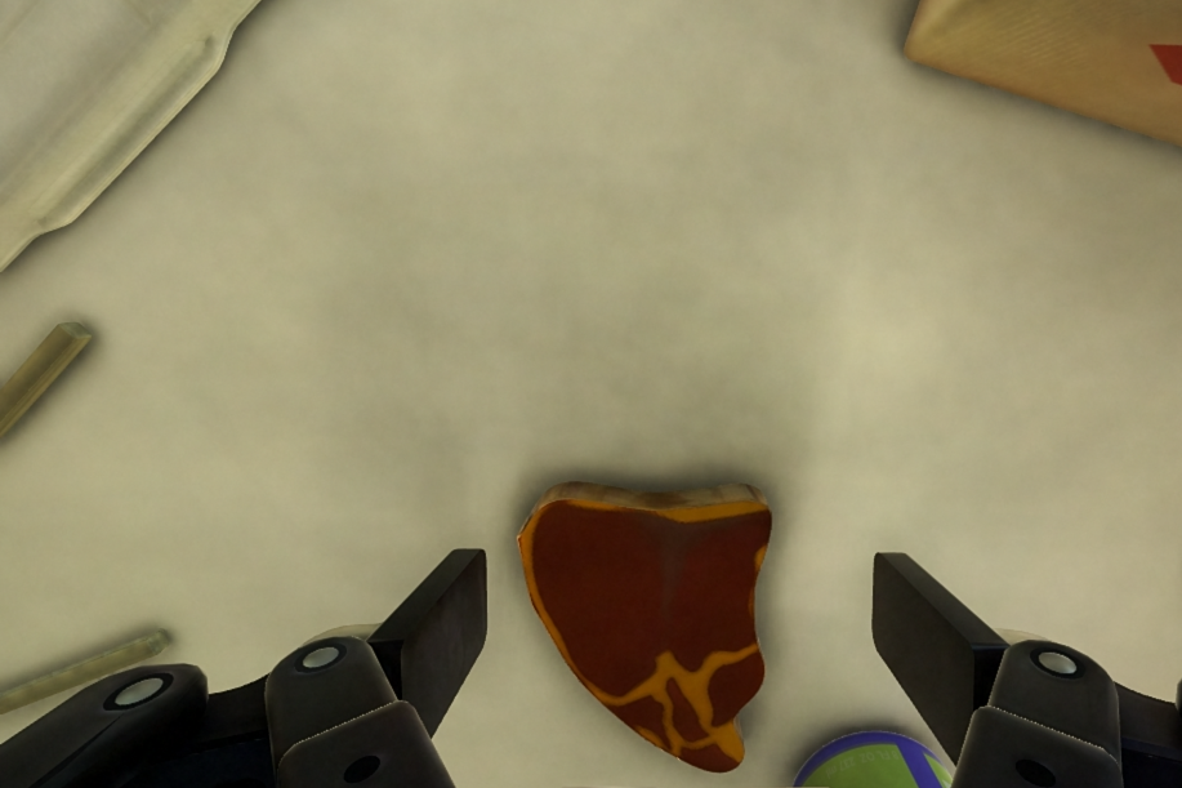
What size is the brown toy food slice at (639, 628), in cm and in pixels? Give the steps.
Actual span ≈ 6.8 cm
Opposite edges: (635, 732), (646, 491)
Span in the image = √((646 − 635)² + (732 − 491)²) = 241 px
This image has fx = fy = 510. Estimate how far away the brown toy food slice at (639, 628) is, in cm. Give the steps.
Distance = focal length × actual span / span in the image = 510 × 6.8 / 241 = 14.4 cm
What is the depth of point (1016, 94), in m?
0.124
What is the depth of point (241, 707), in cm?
6.8
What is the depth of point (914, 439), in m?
0.139
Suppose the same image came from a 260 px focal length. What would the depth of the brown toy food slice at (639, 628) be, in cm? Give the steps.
Distance = focal length × actual span / span in the image = 260 × 6.8 / 241 = 7.3 cm
